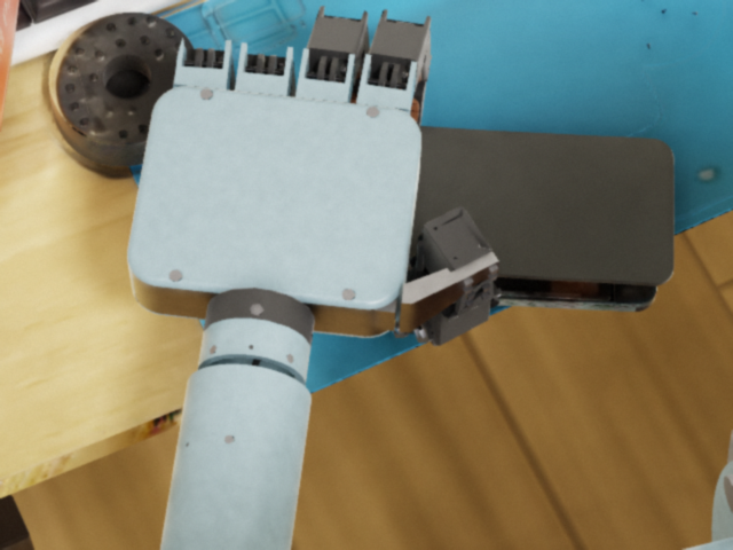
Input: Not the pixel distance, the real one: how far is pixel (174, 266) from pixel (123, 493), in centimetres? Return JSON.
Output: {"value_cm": 93.3}
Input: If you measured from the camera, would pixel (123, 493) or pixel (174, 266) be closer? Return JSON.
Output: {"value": "pixel (174, 266)"}
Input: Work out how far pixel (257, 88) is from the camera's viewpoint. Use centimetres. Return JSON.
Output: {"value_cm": 104.6}
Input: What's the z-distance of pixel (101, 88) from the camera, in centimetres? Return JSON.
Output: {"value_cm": 117.4}
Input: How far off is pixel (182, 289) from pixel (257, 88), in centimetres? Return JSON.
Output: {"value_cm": 9.4}
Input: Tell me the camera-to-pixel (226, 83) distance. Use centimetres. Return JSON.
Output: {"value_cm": 104.7}
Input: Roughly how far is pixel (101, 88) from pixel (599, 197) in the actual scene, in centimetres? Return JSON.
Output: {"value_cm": 22.9}
